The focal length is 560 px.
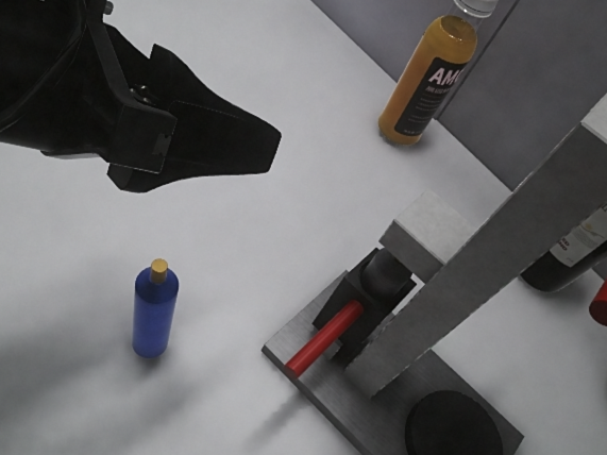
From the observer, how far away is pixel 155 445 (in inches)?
15.86

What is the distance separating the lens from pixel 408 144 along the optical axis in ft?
2.107

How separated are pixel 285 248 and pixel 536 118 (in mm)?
303

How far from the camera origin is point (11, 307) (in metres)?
0.429

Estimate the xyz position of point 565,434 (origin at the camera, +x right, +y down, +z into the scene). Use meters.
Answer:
(0.232, 0.184, 0.499)

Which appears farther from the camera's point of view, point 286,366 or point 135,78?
point 286,366

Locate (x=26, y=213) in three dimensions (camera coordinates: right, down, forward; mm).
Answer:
(-236, -12, 475)

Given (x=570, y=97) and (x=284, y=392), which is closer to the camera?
(x=284, y=392)

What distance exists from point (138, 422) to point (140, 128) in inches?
11.68

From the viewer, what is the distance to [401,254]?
0.340 meters

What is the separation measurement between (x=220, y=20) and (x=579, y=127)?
55.2 centimetres

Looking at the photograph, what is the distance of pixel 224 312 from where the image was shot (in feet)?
1.558

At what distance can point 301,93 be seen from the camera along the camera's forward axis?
2.141 feet

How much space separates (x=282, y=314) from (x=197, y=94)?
303mm

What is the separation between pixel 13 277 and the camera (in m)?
0.442

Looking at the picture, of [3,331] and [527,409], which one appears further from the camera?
[527,409]

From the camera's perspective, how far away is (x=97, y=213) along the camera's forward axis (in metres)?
0.494

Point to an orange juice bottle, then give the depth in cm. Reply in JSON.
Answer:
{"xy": [415, 108], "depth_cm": 59.8}

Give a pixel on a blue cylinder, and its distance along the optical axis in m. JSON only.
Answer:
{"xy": [151, 300], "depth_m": 0.355}
